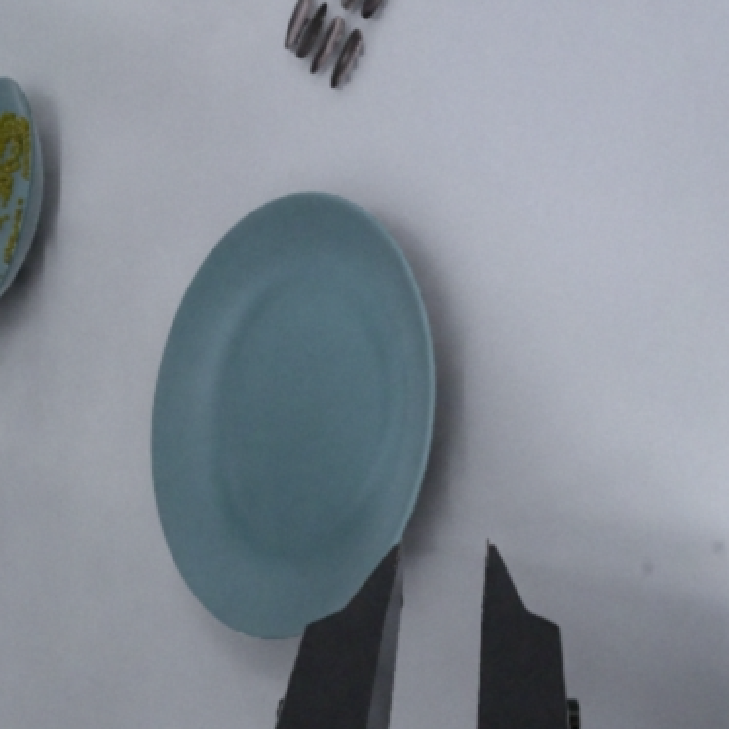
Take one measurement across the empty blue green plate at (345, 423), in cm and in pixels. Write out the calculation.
Physical size ~ 18.2 cm
Opposite edges: (256, 636), (330, 193)
Size in pixels = sqrt((330 - 256)**2 + (636 - 193)**2) = 449 px
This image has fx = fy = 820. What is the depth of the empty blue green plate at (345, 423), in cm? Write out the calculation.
Distance = focal length * physical size / size in pixels = 820 * 18.2 / 449 = 33.2 cm
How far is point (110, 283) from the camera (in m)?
0.487
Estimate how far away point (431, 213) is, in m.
0.326
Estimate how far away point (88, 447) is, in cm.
47.9
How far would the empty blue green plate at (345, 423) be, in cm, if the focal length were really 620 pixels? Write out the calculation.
Distance = focal length * physical size / size in pixels = 620 * 18.2 / 449 = 25.1 cm
